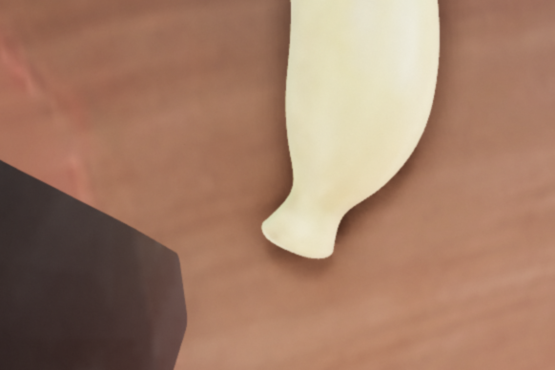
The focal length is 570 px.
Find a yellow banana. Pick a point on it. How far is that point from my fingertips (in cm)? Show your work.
Where the fingertips would meet: pixel (378, 285), depth ≈ 7.6 cm
Yellow banana: pixel (359, 141), depth ≈ 11.3 cm
Forward = object depth − fingertip depth = 11.3 − 7.6 = 3.7 cm
Right of the fingertips ≈ 0.0 cm
Down from the fingertips ≈ -2.2 cm
Distance = √(forward² + right² + down²) = √(3.7² + 0.0² + (-2.2)²) = 4.3 cm
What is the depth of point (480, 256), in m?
0.135
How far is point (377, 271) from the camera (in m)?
0.135
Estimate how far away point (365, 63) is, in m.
0.111
